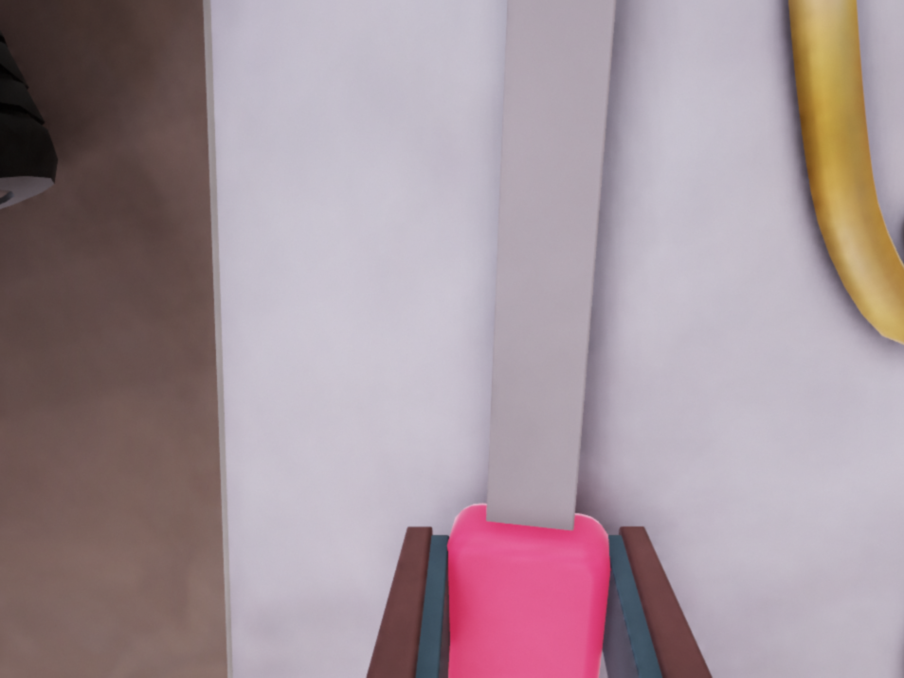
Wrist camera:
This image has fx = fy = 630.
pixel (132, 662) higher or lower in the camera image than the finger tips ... Lower.
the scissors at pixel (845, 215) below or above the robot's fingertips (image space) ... Above.
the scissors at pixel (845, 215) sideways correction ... 4.8 centimeters to the right.
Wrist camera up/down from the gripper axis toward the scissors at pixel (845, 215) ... Up.
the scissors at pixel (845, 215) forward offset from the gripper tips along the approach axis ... 1.1 centimeters.
